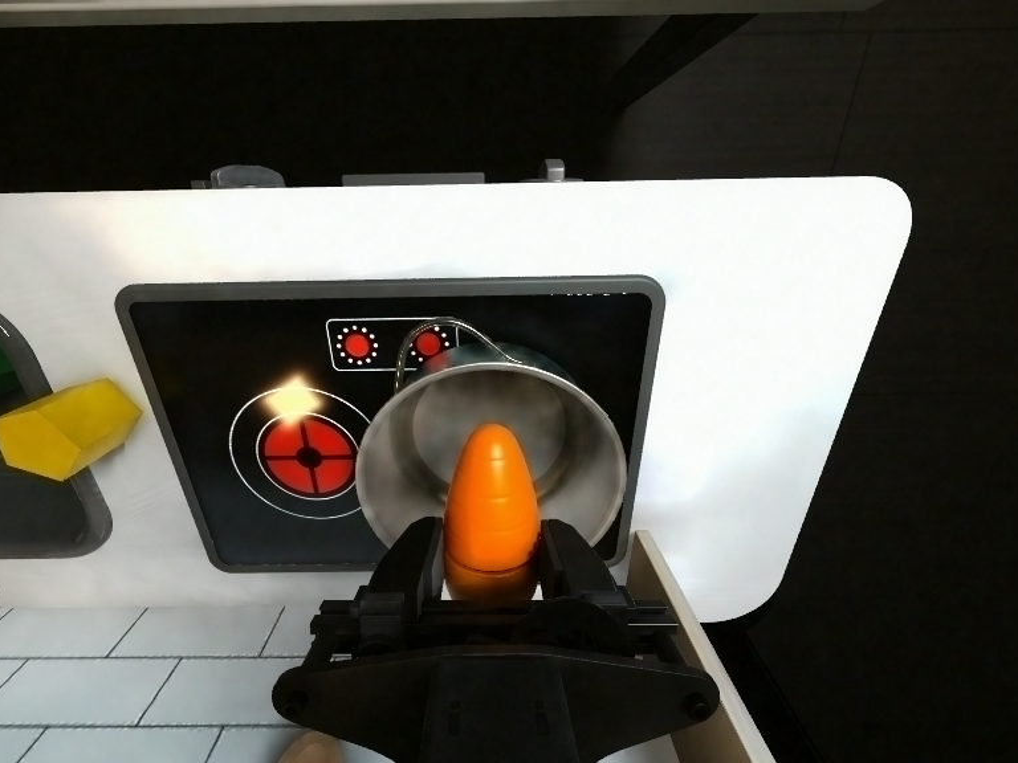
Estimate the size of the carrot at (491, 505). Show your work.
Physical size ~ 4.9 cm
Opposite edges: (491, 423), (491, 571)
Size in the image = 571 - 423 = 148 px
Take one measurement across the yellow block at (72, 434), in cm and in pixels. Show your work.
Physical size ~ 4.0 cm
Opposite edges: (55, 393), (86, 466)
Size in the image = sqrt((86 - 55)**2 + (466 - 393)**2) = 79 px
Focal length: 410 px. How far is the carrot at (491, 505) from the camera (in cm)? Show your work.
Distance = focal length * physical size / size in the image = 410 * 4.9 / 148 = 13.6 cm
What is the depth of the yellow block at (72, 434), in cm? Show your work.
Distance = focal length * physical size / size in the image = 410 * 4.0 / 79 = 20.8 cm
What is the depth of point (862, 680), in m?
1.204
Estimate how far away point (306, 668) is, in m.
0.093
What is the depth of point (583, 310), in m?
0.204
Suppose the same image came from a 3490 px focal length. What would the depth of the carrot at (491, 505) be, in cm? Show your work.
Distance = focal length * physical size / size in the image = 3490 * 4.9 / 148 = 115.5 cm
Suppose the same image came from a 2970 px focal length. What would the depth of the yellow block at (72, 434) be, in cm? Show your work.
Distance = focal length * physical size / size in the image = 2970 * 4.0 / 79 = 150.4 cm
